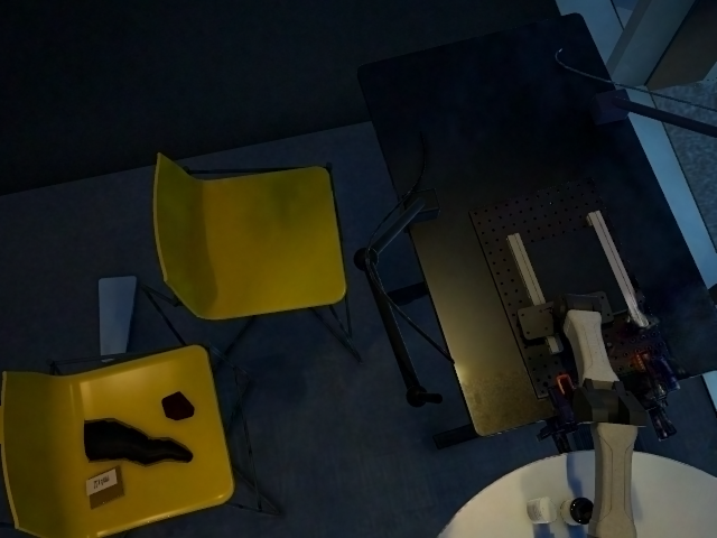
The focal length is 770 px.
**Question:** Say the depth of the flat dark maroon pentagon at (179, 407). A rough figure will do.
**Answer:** Approx. 6 ft

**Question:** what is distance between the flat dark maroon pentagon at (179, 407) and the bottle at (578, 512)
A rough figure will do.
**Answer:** Approx. 3 ft

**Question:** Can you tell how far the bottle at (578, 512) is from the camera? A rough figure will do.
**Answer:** Approx. 5 ft

